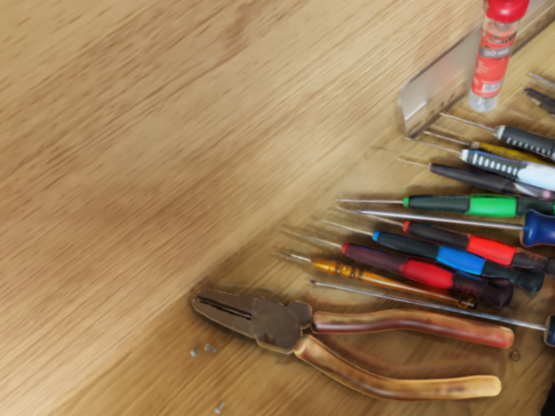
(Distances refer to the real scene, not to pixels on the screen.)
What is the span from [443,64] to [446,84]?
1.3 centimetres

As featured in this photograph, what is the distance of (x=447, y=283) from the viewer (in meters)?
0.411

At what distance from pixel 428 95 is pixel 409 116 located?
0.019 m

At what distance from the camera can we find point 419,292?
0.415 metres

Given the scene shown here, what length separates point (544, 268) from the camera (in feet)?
1.349

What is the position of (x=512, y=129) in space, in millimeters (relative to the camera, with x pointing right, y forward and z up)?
(147, 457, 49)

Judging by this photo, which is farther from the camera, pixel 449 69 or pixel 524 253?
pixel 449 69

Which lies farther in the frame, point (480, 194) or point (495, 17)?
point (480, 194)

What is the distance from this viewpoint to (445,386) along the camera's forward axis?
0.382m

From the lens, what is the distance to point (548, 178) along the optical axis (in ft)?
1.426

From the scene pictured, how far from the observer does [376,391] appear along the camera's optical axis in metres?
0.386

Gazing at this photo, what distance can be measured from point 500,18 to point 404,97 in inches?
3.24

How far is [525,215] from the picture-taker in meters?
0.419

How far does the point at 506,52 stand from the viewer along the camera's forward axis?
42.9cm

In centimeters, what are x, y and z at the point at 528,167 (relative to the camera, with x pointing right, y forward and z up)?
(15.1, 43.9, 2.4)

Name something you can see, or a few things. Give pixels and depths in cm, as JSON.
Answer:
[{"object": "red banded precision screwdriver", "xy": [532, 259], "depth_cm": 41.2}, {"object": "pliers", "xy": [277, 334], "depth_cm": 40.6}]

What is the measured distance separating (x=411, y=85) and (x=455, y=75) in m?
0.036

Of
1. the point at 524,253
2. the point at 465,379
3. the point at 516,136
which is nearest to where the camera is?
the point at 465,379
